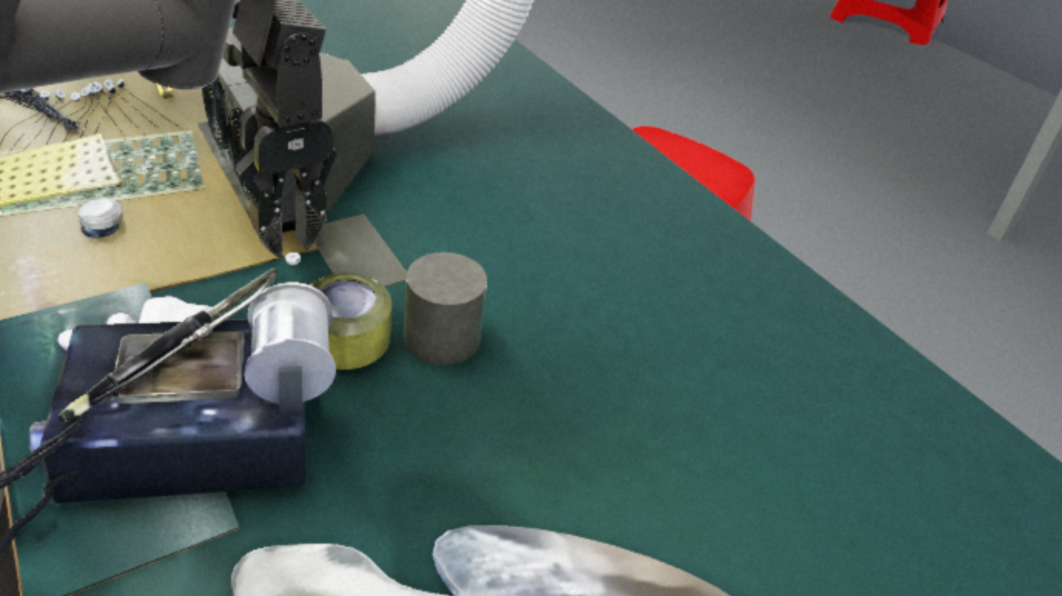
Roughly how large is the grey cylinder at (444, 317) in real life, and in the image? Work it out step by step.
Actual size ~ 11.0 cm
Edges: (442, 364), (447, 252)
Size in pixels = sqrt((447 - 442)**2 + (364 - 252)**2) = 112 px
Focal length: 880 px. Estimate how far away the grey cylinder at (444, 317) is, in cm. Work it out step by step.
Depth = focal length * actual size / size in pixels = 880 * 11.0 / 112 = 86.4 cm
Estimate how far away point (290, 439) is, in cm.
69.2
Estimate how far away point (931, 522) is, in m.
0.76
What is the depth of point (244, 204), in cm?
105.2
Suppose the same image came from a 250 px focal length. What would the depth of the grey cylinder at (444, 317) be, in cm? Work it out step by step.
Depth = focal length * actual size / size in pixels = 250 * 11.0 / 112 = 24.6 cm
